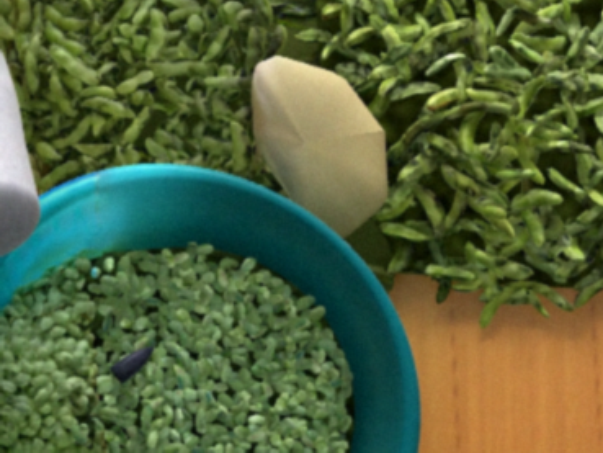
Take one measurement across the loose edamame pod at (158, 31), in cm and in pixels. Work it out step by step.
Actual size ≈ 4.3 cm
Opposite edges: (154, 60), (161, 11)
Size in pixels = √((161 − 154)² + (60 − 11)²) = 49 px
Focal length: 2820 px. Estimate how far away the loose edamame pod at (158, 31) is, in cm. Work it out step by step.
Distance = focal length × actual size / size in pixels = 2820 × 4.3 / 49 = 247.5 cm
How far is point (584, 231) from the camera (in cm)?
250.9
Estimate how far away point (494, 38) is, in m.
2.495
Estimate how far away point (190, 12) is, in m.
2.489
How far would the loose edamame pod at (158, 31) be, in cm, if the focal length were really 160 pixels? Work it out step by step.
Distance = focal length × actual size / size in pixels = 160 × 4.3 / 49 = 14.0 cm
